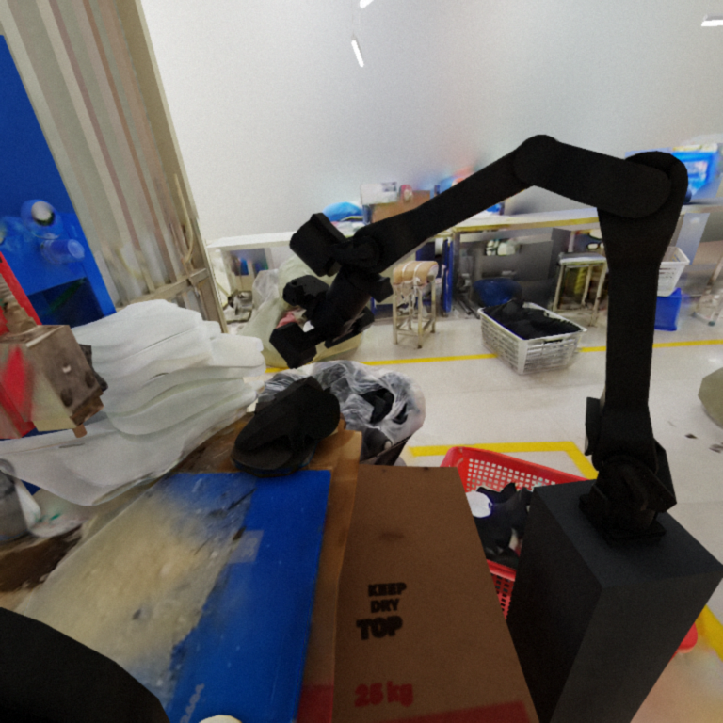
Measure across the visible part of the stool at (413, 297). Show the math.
Physical size ≈ 50.8 cm
Opposite edges: (413, 334), (415, 260)
Apparent size = √((415 - 413)² + (334 - 260)²) = 74 px
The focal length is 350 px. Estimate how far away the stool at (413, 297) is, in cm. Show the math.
Depth = focal length · physical size / apparent size = 350 · 50.8 / 74 = 240.3 cm
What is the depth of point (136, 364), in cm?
51.5
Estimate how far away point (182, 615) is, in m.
0.378
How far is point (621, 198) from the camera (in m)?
0.276
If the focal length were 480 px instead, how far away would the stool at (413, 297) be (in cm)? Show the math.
Depth = focal length · physical size / apparent size = 480 · 50.8 / 74 = 329.5 cm
